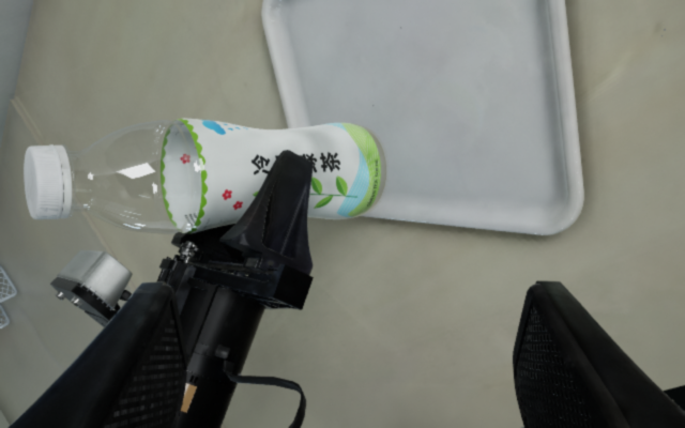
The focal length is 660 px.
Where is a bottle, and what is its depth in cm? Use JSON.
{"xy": [202, 156], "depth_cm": 37.5}
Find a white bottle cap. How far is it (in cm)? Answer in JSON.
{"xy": [40, 167], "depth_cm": 33.9}
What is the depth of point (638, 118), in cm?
37.9
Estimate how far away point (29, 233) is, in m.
1.18
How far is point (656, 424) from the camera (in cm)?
8.5
